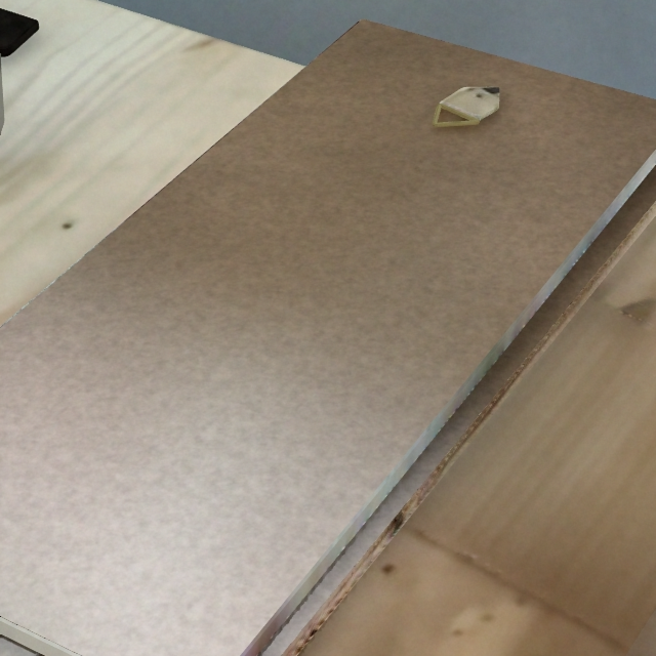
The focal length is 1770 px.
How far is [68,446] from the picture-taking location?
1.549 feet

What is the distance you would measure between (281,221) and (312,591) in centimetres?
14.0

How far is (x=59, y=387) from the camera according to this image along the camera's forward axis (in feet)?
1.611

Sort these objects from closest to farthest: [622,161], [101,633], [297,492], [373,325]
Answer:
[101,633] → [297,492] → [373,325] → [622,161]

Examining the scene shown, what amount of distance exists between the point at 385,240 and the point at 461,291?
0.034m

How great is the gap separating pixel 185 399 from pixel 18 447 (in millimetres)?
47

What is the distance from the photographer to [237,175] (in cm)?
57.2

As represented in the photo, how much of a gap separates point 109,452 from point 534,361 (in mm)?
136

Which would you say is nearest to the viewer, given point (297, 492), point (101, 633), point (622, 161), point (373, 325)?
point (101, 633)

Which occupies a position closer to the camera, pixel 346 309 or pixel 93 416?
pixel 93 416

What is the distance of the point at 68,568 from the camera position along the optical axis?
1.435 ft

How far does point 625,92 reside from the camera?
1.992 ft

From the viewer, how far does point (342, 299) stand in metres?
0.520

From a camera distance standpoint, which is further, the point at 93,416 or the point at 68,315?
the point at 68,315

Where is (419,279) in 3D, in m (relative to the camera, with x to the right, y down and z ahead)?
(0.027, -0.014, 0.527)

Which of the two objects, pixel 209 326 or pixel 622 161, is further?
pixel 622 161

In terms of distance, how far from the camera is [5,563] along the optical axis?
0.439 metres

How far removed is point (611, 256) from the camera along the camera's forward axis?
0.564 meters

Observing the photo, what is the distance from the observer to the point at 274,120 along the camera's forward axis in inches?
23.53

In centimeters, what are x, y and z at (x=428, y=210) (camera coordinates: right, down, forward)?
(3.2, -3.7, 55.5)

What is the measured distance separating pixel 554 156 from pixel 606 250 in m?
0.036

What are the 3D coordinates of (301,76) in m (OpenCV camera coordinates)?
(-0.009, -0.088, 0.620)

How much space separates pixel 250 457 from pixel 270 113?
0.171 m
